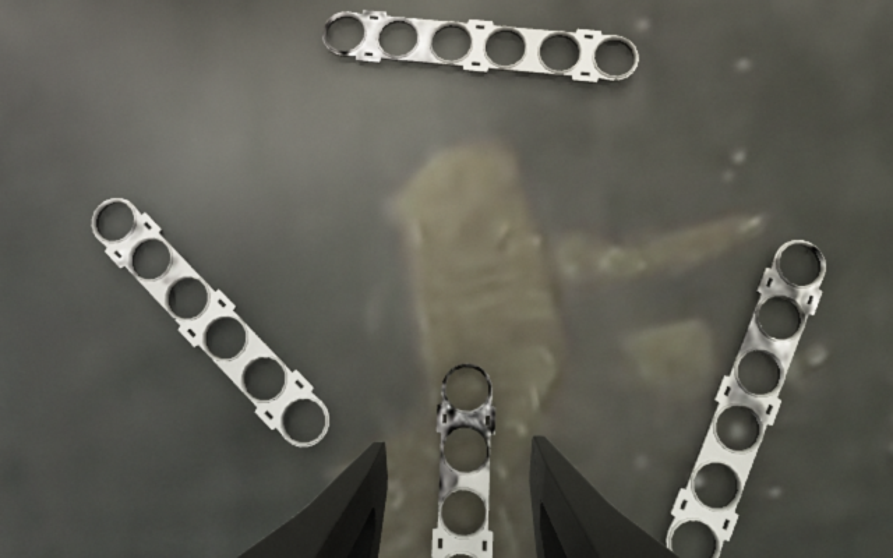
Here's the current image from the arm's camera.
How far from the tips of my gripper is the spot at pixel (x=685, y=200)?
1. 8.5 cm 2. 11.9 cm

2

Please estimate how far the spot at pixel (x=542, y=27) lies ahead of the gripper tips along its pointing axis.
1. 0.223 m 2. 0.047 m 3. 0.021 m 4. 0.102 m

4

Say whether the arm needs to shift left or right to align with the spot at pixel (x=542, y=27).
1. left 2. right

2

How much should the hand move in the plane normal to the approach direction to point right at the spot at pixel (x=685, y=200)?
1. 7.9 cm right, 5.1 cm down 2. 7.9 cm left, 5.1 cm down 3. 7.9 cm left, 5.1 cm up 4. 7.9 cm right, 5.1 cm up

4

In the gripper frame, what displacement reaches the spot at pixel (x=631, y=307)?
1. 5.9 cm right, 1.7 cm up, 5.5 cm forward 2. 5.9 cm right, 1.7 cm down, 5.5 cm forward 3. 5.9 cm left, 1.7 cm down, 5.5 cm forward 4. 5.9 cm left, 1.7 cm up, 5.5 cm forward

1

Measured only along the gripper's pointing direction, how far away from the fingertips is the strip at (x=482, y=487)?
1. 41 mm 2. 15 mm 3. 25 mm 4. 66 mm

3

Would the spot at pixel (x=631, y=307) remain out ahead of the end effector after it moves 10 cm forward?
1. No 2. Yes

1

